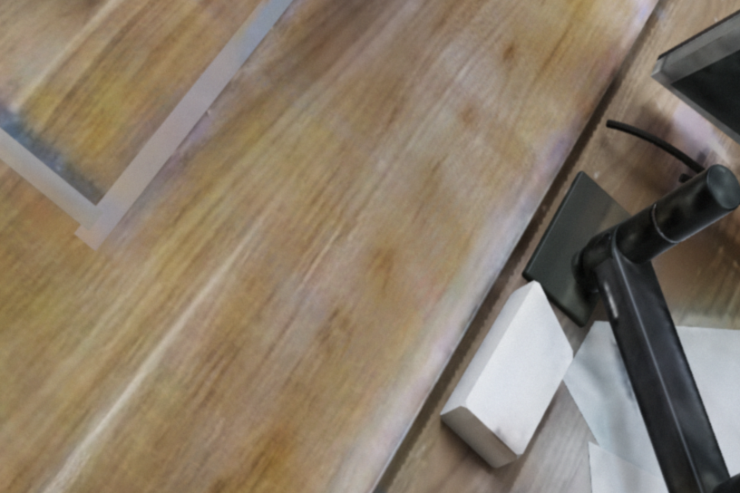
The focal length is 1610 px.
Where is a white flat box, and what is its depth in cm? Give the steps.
Position in the image: (519, 397)
Edge pixels: (477, 351), (552, 396)
Apparent size = √((552 − 477)² + (396 − 351)²) = 87 px
True size ≈ 6.7 cm
Depth = focal length × true size / apparent size = 1610 × 6.7 / 87 = 124.0 cm
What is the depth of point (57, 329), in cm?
100.5
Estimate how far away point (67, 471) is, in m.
0.974
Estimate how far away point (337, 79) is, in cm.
120.1
